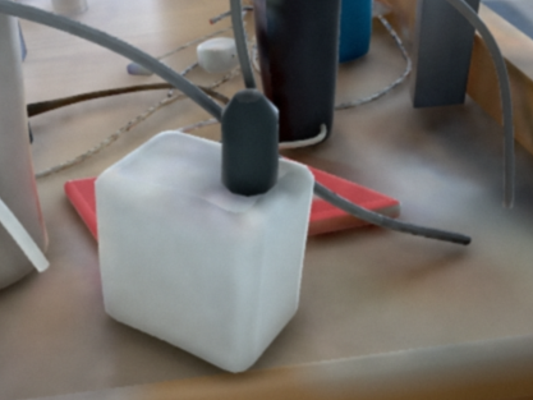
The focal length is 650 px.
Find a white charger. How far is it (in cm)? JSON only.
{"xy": [194, 249], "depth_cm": 17.9}
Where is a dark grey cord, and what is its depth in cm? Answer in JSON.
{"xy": [37, 15], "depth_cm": 16.4}
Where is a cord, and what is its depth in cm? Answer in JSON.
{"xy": [38, 175], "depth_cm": 31.3}
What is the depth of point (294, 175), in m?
0.18
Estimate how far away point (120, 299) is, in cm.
21.3
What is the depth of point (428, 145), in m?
0.30
